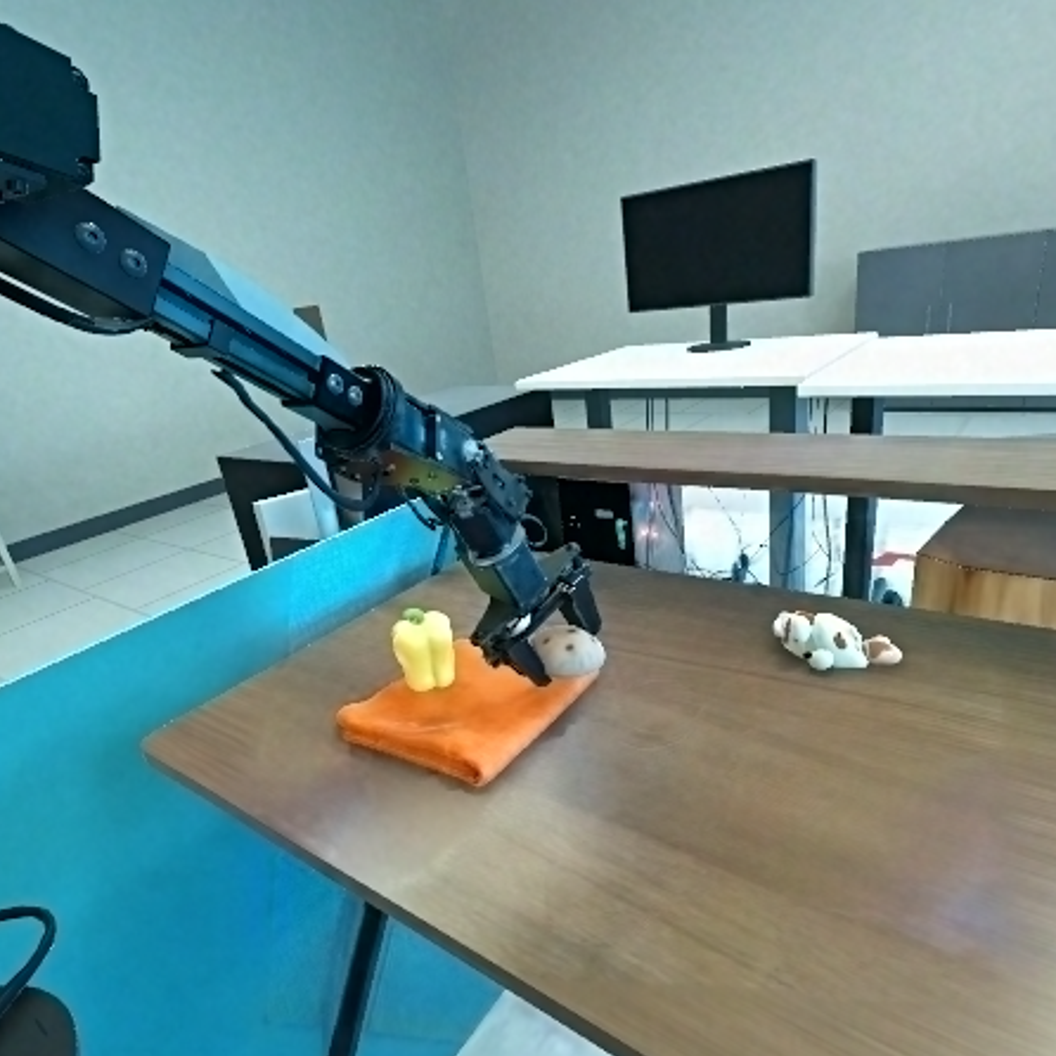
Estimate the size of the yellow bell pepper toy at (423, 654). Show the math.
True span: about 6.2 cm
Endpoints: (417, 608), (429, 688)
Apparent span = sqrt((429 - 417)^2 + (688 - 608)^2) = 81 px
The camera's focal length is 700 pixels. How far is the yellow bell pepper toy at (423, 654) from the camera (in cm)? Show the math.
Distance from the camera = focal length * true span / apparent span = 700 * 6.2 / 81 = 53.6 cm
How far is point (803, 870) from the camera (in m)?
0.368
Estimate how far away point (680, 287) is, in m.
2.209
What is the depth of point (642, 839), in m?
0.401
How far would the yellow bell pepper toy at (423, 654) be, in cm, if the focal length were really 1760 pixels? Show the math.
Distance from the camera = focal length * true span / apparent span = 1760 * 6.2 / 81 = 134.7 cm
